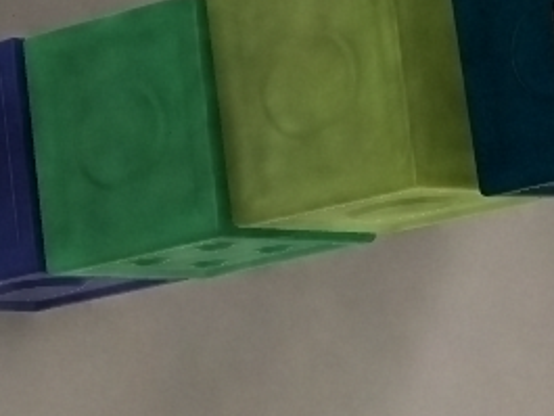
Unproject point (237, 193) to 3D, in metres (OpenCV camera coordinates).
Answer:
(-0.009, -0.003, 1.001)

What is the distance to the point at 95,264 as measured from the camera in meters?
1.025

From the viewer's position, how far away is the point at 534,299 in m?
1.259

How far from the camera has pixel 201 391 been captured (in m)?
1.149

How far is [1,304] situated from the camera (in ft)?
3.576

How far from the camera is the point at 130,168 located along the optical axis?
1.018 m

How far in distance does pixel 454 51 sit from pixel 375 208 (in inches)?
1.53

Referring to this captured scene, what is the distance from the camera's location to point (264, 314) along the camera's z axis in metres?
1.172

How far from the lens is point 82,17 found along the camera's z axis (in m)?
1.140

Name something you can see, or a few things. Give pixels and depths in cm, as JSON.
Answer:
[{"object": "green cube", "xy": [159, 197], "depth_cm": 101.3}]

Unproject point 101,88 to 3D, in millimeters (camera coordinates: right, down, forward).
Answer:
(-39, -26, 1026)

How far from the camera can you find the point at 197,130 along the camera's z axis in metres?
1.005
